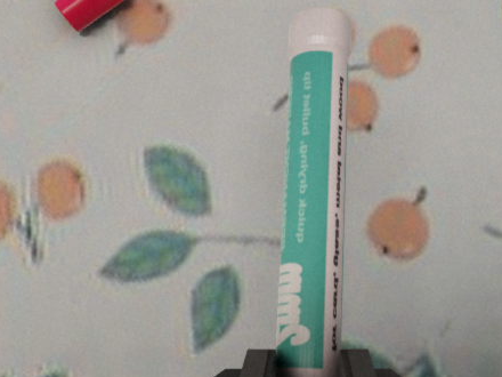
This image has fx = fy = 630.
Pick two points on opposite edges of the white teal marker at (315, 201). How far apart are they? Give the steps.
Actual span ≈ 1.6 cm
Opposite edges: (283, 200), (344, 202)
Span in pixels = sqrt((344 - 283)^2 + (202 - 200)^2) = 61 px
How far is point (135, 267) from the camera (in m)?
0.25
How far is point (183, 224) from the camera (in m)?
0.26
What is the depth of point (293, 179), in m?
0.16
